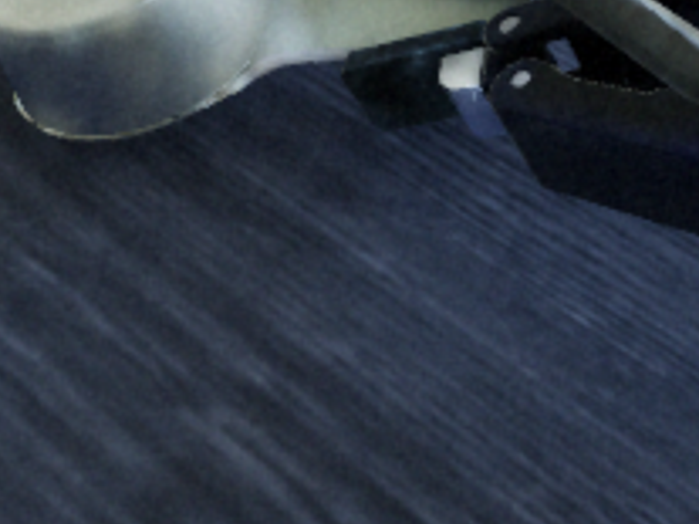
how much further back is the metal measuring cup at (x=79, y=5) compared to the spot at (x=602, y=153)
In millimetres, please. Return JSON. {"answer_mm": 46}
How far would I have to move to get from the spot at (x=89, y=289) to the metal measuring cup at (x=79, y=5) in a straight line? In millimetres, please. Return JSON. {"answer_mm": 64}
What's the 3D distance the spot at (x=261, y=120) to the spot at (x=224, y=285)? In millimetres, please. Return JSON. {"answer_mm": 51}
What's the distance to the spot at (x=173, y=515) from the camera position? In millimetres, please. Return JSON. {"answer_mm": 259}
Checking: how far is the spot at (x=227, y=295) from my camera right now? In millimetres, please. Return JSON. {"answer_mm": 289}
